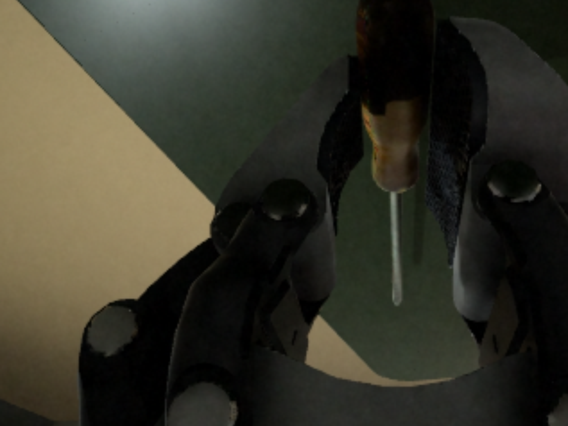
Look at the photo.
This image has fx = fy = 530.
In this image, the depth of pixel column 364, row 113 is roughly 13.3 cm.
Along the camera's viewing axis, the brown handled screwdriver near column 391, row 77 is 11.5 cm out.
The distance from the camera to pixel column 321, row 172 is 10.0 cm.
